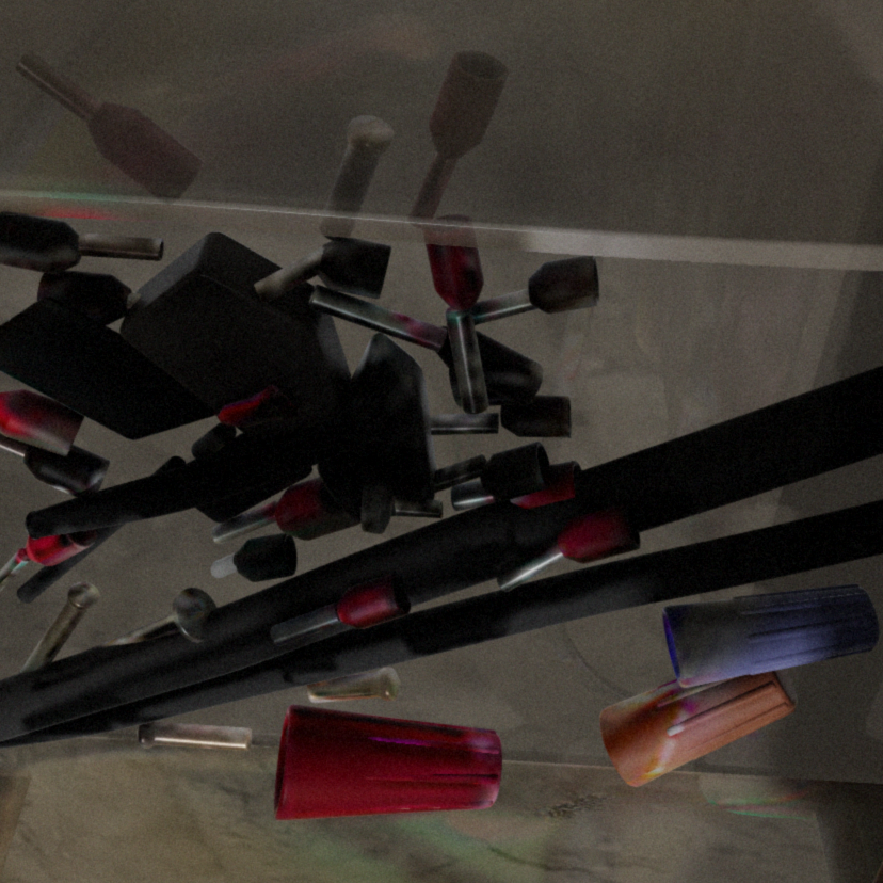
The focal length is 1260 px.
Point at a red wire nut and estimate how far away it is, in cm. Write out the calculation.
Location: (392, 756)
Edges: (277, 761), (498, 788)
Apparent size = √((498 - 277)² + (788 - 761)²) = 223 px
Actual size ≈ 2.7 cm
Depth = focal length · actual size / apparent size = 1260 · 2.7 / 223 = 15.3 cm
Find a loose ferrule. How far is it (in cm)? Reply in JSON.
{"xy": [540, 421], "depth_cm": 11.5}
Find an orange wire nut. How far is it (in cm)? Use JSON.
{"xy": [683, 731], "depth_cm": 13.8}
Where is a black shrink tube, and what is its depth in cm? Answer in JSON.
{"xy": [787, 449], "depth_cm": 11.3}
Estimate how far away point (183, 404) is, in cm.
11.9
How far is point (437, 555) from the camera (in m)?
0.125
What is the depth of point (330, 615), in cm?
12.9
